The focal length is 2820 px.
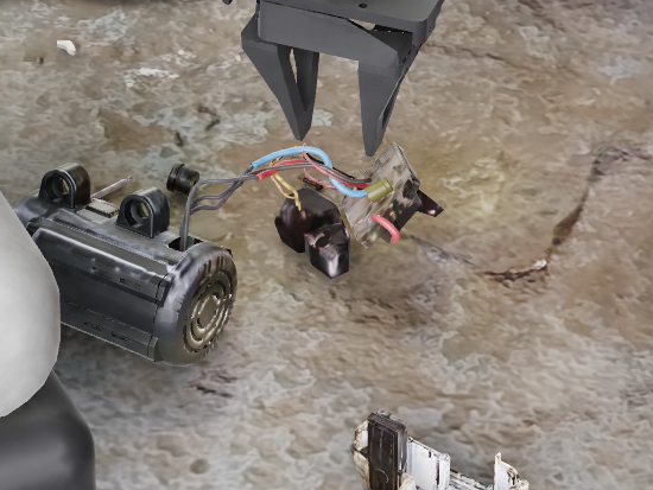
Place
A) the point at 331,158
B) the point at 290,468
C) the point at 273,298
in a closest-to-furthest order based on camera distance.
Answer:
the point at 290,468 → the point at 273,298 → the point at 331,158

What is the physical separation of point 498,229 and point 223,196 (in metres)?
0.175

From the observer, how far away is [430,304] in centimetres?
144.8

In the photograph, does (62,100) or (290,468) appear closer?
(290,468)

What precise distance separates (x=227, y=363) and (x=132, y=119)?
21.7cm

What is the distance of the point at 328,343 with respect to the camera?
1.420 metres

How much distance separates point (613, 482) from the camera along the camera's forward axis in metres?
1.346

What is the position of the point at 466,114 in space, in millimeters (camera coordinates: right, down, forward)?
(78, -73, 1585)

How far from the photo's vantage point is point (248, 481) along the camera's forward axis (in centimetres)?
133.6

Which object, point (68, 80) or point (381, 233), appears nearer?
point (381, 233)

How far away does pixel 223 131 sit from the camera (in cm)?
156.3

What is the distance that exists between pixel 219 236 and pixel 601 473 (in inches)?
10.16

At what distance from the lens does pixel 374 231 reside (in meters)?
1.424

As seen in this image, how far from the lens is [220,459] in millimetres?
1348

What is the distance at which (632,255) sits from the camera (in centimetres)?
148.7

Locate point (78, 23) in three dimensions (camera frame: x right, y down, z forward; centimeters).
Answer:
(-14.4, -12.9, 164.3)

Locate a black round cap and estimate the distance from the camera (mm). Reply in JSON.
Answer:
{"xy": [182, 184], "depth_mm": 1504}

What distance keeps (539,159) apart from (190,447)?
30.6 centimetres
